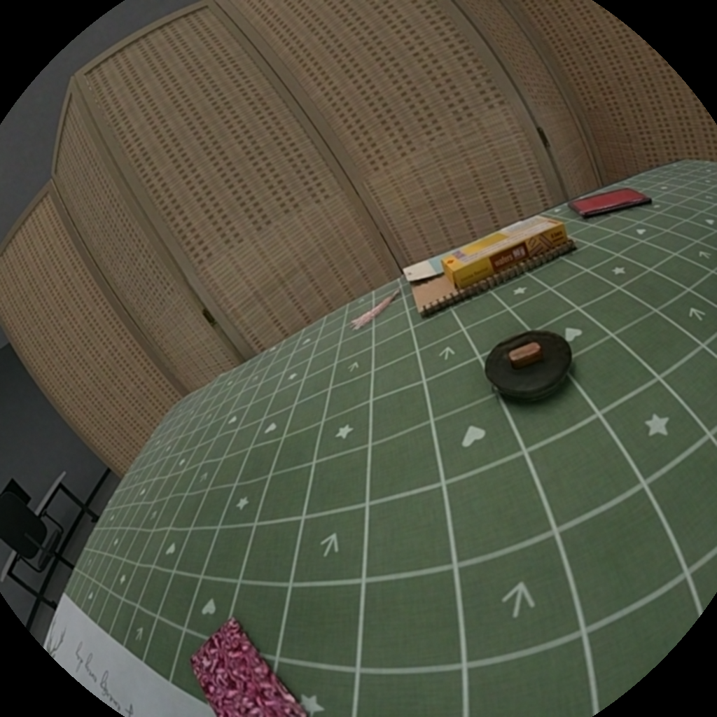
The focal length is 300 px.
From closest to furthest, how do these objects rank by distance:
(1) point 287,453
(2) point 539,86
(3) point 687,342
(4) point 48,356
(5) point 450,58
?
(3) point 687,342, (1) point 287,453, (5) point 450,58, (2) point 539,86, (4) point 48,356

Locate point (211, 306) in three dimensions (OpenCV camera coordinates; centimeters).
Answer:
(-31.6, -11.2, 57.5)

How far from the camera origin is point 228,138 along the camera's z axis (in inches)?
18.87

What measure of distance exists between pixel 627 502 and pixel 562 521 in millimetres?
32

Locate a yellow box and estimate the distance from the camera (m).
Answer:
(535, 234), 0.257 m

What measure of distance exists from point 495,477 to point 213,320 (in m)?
0.61

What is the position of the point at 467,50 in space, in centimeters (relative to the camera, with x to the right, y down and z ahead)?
(20.7, -58.6, 31.0)

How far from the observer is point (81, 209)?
53.3 centimetres

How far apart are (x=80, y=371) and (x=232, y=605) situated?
1.12m

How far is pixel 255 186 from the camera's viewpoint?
53.8 cm

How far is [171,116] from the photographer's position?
408 mm

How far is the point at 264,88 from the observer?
0.46 m

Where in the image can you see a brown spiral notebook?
[446,296]

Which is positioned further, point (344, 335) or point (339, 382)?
point (344, 335)

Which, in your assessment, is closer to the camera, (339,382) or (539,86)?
(339,382)

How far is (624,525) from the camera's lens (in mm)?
72

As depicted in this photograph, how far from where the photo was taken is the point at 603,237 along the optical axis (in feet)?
0.78

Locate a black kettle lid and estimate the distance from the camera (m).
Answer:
[547,355], 0.153 m

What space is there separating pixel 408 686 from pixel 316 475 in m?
0.16

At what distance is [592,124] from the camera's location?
48.5cm
